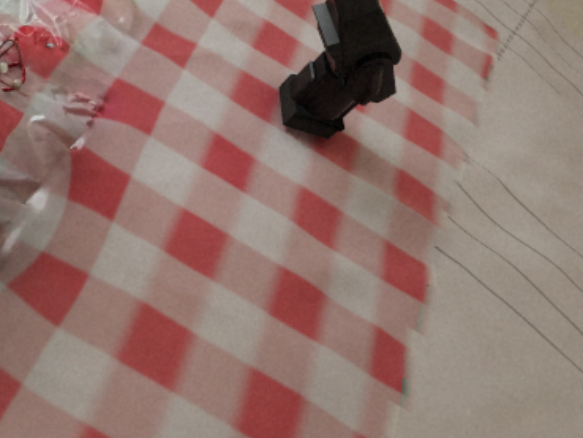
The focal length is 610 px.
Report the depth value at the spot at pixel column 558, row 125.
about 42.2 inches

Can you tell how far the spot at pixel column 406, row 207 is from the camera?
about 30.5 inches

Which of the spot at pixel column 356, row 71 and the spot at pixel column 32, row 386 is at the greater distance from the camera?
the spot at pixel column 356, row 71

